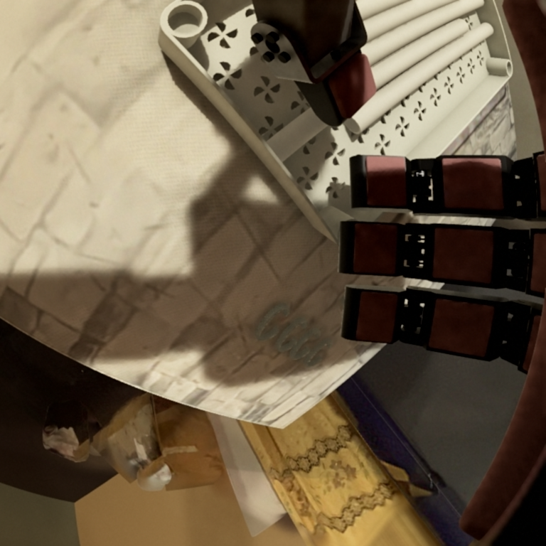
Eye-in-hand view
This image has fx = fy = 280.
* **nearer the camera, the c-shaped clip at column 286, row 311 or pixel column 340, row 20:** pixel column 340, row 20
* **direct distance the white tube at column 366, row 114–the c-shaped clip at column 286, row 311 (centimetres):** 14
* **depth reading for the white tube at column 366, row 114 (centimetres):** 13
* **pixel column 408, row 287 camera distance (centimetres):** 13
* **pixel column 352, row 178 → pixel column 340, row 20 length (centimetres):** 7
